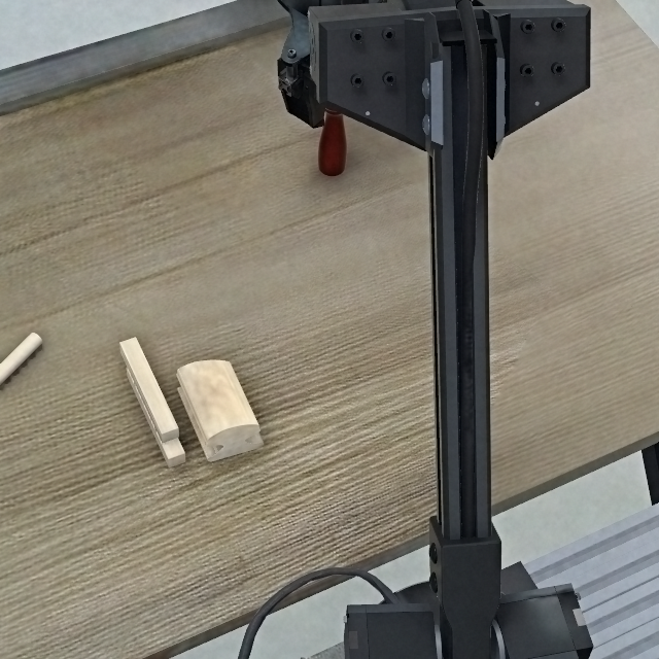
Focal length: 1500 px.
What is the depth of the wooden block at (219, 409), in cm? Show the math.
Actual size ≈ 5.8 cm
Edges: (198, 361), (238, 453)
Size in pixels = √((238 - 198)² + (453 - 361)²) = 100 px
Distance from the camera = focal length · actual size / size in pixels = 1500 · 5.8 / 100 = 87.0 cm
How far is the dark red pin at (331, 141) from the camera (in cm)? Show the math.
Actual size ≈ 1.8 cm
Edges: (319, 141), (347, 141)
Size in pixels = 347 - 319 = 28 px
Distance from the camera = focal length · actual size / size in pixels = 1500 · 1.8 / 28 = 96.4 cm
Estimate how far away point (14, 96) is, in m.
1.022
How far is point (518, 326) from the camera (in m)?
0.921
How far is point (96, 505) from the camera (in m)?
0.837
